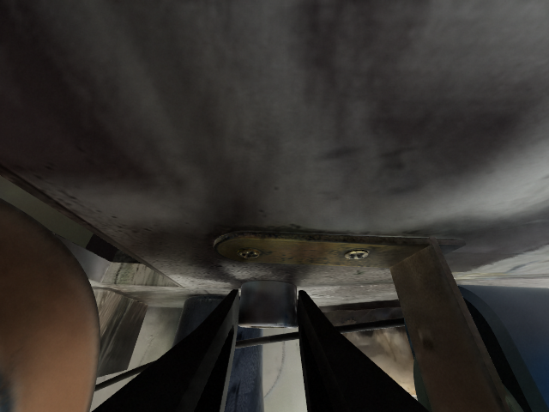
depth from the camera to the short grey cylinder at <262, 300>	96 mm
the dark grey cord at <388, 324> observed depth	91 mm
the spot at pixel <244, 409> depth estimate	112 mm
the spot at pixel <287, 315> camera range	95 mm
